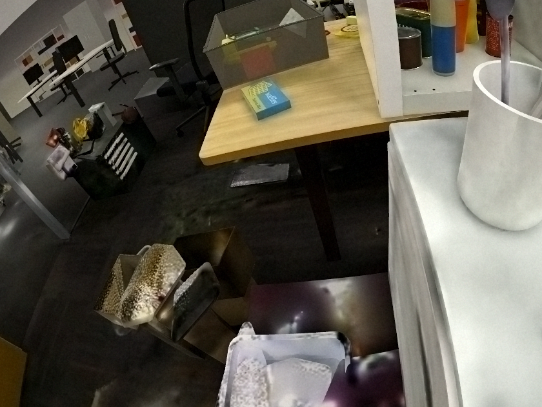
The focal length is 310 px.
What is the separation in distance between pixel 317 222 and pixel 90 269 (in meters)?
1.489

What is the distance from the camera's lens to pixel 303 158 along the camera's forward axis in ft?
2.991

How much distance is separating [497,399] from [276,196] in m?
1.589

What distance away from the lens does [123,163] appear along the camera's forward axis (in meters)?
2.094

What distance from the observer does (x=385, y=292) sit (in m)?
0.723

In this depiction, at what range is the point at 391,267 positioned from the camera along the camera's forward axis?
353 mm

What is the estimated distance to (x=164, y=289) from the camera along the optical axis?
0.710m

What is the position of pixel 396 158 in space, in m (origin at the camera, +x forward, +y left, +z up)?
(0.228, -0.097, 0.035)

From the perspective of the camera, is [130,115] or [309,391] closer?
[309,391]

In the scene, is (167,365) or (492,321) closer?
(492,321)

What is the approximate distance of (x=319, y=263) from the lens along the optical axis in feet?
4.335

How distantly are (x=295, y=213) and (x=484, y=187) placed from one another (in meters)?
1.414

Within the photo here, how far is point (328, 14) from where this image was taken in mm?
1172

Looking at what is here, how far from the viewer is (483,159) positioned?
13.4cm

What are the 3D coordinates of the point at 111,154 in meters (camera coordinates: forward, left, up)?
(1.998, 1.125, 0.336)

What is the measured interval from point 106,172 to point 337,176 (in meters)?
1.580
